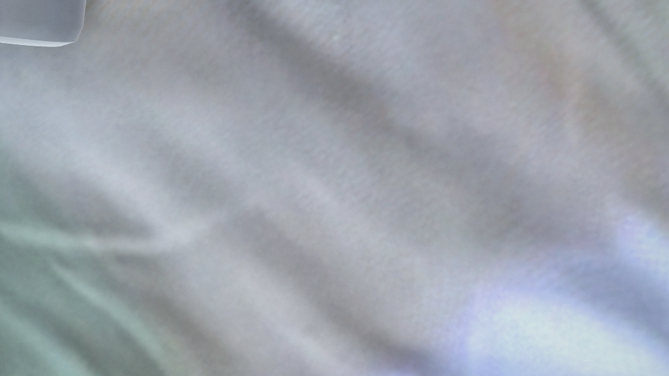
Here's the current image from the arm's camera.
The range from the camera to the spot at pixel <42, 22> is 6.4 in.
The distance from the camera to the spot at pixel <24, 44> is 6.4 in.
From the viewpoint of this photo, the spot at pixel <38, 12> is 6.3 in away.
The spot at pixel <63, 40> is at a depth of 6.7 in.
